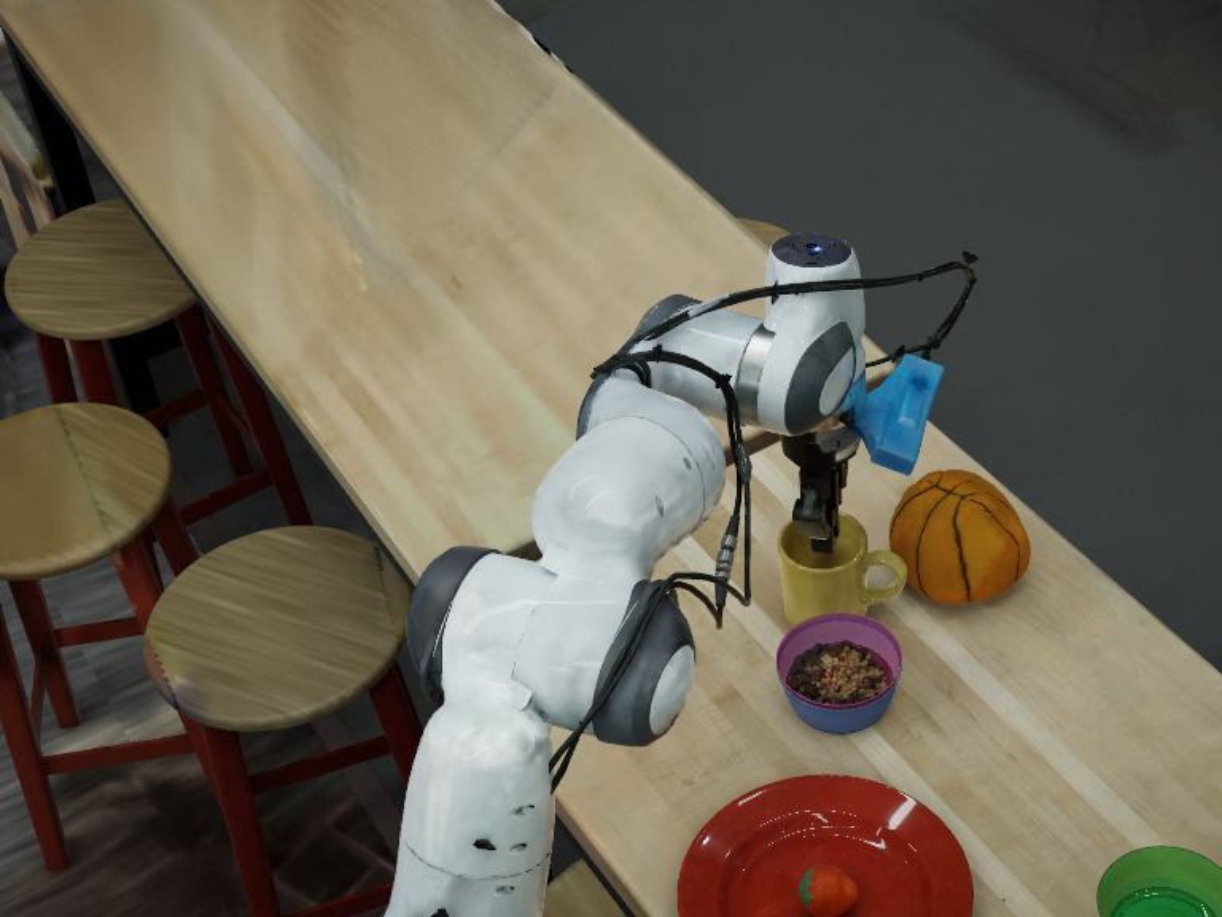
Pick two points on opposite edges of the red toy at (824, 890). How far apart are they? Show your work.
True size: about 4.6 cm
Edge pixels: (806, 872), (844, 910)
Size in the image = sqrt((844 - 806)^2 + (910 - 872)^2) = 54 px
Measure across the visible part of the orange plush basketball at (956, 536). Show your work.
True size: about 14.2 cm
Edge pixels: (921, 474), (992, 598)
Size in the image = sqrt((992 - 921)^2 + (598 - 474)^2) = 143 px
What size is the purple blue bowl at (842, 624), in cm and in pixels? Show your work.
True size: about 12.0 cm
Edge pixels: (776, 661), (902, 661)
Size in the image = 902 - 776 = 126 px
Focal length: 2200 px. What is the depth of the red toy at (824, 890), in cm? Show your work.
Depth = focal length * true size / size in the image = 2200 * 4.6 / 54 = 187.4 cm
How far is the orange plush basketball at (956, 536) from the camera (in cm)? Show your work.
Depth = focal length * true size / size in the image = 2200 * 14.2 / 143 = 218.5 cm
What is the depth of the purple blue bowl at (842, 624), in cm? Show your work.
Depth = focal length * true size / size in the image = 2200 * 12.0 / 126 = 209.5 cm
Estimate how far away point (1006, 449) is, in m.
3.756
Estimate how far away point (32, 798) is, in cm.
315.6
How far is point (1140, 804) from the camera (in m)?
2.000
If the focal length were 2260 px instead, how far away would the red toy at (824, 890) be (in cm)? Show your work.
Depth = focal length * true size / size in the image = 2260 * 4.6 / 54 = 192.5 cm
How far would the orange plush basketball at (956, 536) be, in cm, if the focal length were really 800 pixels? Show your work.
Depth = focal length * true size / size in the image = 800 * 14.2 / 143 = 79.4 cm
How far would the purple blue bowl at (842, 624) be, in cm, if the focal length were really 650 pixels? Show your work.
Depth = focal length * true size / size in the image = 650 * 12.0 / 126 = 61.9 cm
